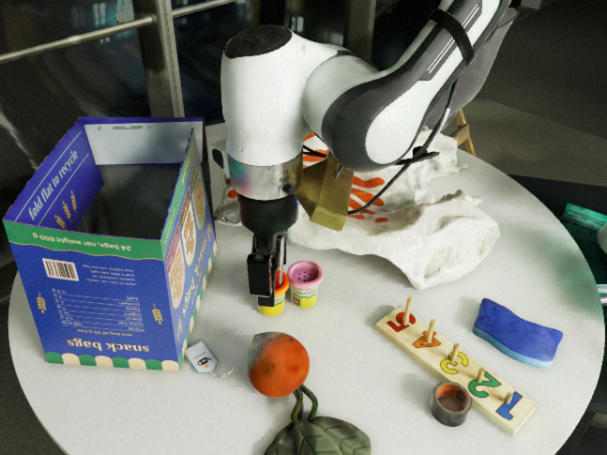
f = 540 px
- the blue sponge @ (503, 323) camera distance (m): 0.76
- the tape roll @ (439, 390) distance to camera (m): 0.67
- the wooden number peg board @ (399, 326) camera range (m): 0.76
